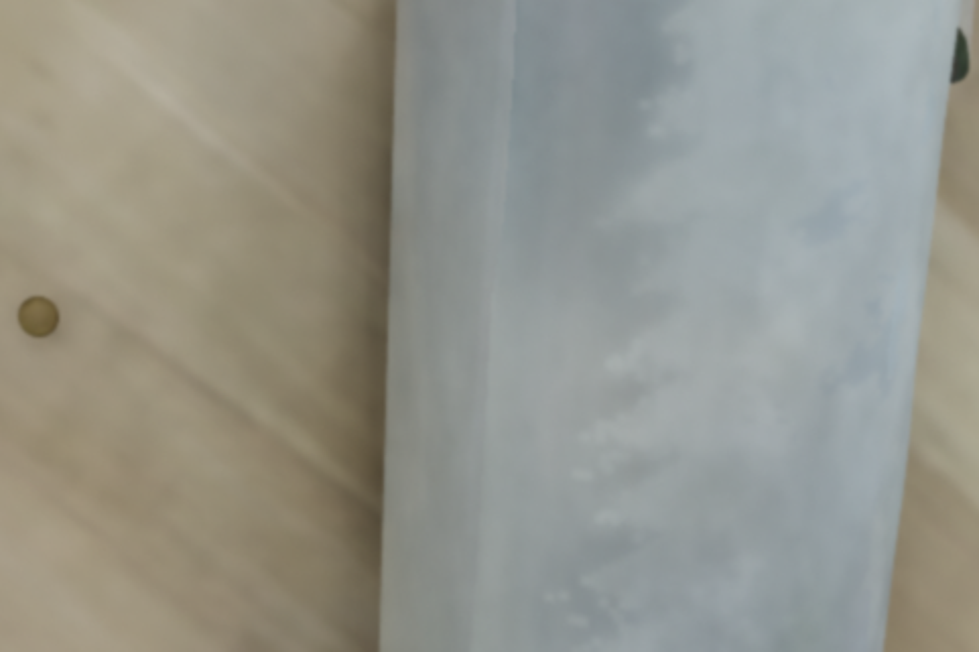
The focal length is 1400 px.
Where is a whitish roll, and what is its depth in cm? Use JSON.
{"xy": [715, 234], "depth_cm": 12.9}
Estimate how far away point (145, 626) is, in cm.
19.5
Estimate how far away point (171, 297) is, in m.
0.19
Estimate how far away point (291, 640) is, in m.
0.20
